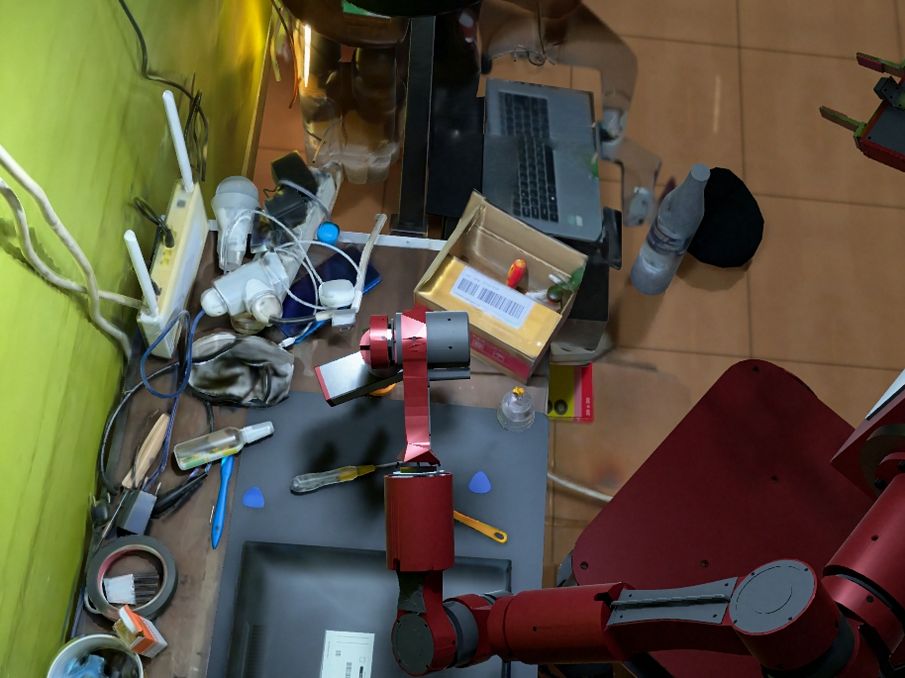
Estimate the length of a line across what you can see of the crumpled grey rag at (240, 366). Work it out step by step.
True span ≈ 9.1 cm
Endpoints: (236, 402), (245, 334)
Apparent span = √((245 - 236)² + (402 - 334)²) = 69 px
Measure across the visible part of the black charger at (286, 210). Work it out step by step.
True span ≈ 5.5 cm
Endpoints: (276, 194), (297, 226)
Apparent span = √((297 - 276)² + (226 - 194)²) = 38 px
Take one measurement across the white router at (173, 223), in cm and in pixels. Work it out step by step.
True span ≈ 9.2 cm
Endpoints: (142, 215), (207, 233)
Apparent span = √((207 - 142)² + (233 - 215)²) = 67 px
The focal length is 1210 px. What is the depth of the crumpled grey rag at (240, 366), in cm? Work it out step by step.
Depth = focal length · true span / apparent span = 1210 · 9.1 / 69 = 159.6 cm
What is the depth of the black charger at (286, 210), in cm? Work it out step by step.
Depth = focal length · true span / apparent span = 1210 · 5.5 / 38 = 175.1 cm
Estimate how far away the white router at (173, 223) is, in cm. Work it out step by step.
Depth = focal length · true span / apparent span = 1210 · 9.2 / 67 = 166.1 cm
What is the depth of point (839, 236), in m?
2.654
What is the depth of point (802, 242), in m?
2.637
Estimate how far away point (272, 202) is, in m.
1.656
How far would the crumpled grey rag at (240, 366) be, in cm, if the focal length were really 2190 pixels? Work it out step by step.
Depth = focal length · true span / apparent span = 2190 · 9.1 / 69 = 288.8 cm
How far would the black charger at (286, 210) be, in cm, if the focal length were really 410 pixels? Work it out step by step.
Depth = focal length · true span / apparent span = 410 · 5.5 / 38 = 59.3 cm
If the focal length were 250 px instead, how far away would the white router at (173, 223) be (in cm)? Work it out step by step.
Depth = focal length · true span / apparent span = 250 · 9.2 / 67 = 34.3 cm
